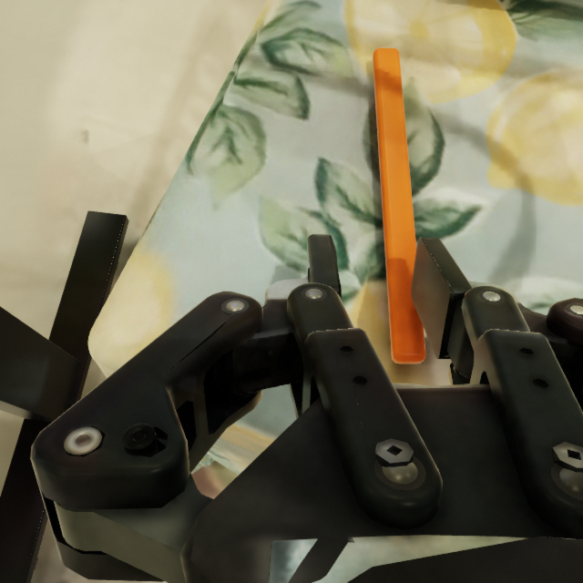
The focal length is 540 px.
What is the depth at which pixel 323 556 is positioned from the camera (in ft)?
0.226

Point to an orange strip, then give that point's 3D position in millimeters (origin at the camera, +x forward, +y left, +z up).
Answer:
(400,256), at (191, -38, 12)

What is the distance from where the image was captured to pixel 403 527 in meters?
0.072

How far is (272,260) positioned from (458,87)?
0.112 meters

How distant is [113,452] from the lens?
0.273 ft

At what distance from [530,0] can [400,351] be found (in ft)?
0.604

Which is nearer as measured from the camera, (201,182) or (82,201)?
(201,182)

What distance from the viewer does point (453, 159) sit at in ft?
0.716

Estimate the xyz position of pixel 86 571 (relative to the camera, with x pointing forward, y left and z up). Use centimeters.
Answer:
(9.1, 3.4, -4.7)

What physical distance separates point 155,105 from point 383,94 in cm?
104.4

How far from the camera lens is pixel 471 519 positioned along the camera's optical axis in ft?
0.242

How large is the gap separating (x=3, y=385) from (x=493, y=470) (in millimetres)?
692

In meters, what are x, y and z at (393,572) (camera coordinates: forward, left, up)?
(0.046, -0.008, -0.023)

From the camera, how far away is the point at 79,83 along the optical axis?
1180 millimetres

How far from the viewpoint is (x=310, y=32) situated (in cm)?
24.3

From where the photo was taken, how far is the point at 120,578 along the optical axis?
92 millimetres

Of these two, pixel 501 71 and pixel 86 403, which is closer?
pixel 86 403

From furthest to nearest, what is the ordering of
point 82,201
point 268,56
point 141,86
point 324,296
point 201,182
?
1. point 141,86
2. point 82,201
3. point 268,56
4. point 201,182
5. point 324,296
